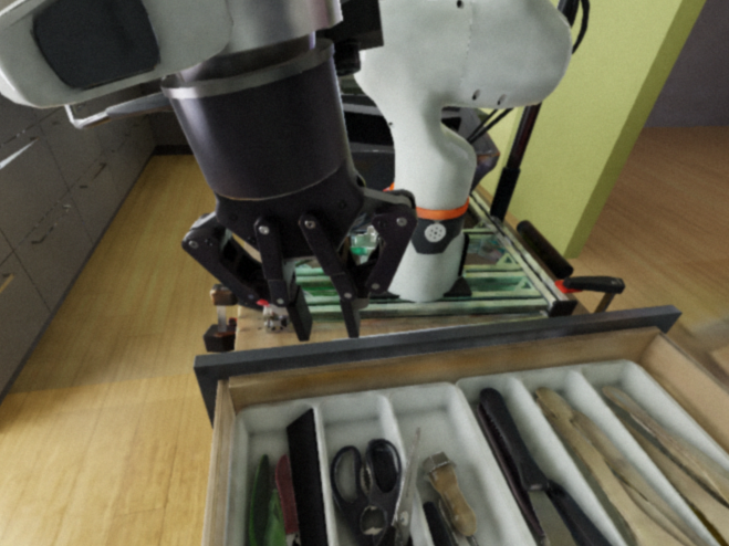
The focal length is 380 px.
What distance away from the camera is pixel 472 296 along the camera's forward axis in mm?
636

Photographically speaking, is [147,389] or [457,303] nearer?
[457,303]

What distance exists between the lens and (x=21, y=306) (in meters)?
1.323

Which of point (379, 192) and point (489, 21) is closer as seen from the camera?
point (379, 192)

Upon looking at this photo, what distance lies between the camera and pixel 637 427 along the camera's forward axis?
1.744ft

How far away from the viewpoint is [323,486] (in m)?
0.393

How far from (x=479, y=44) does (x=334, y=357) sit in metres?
0.384

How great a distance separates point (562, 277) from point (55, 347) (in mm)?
1821

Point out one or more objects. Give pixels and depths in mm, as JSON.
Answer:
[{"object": "black scissors", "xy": [364, 502], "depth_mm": 405}]

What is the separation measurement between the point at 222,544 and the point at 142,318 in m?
1.565

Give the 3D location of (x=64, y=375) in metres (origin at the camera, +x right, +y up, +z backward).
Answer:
(-1.142, -0.393, -1.384)

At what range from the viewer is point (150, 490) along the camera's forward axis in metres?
1.086

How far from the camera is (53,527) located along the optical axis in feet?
3.245

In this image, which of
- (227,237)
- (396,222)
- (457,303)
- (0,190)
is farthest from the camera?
(0,190)

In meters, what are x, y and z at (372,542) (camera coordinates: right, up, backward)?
(0.007, -0.277, -0.380)

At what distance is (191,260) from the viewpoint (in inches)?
79.72

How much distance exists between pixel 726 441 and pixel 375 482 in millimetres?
444

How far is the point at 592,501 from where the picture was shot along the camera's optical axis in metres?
0.407
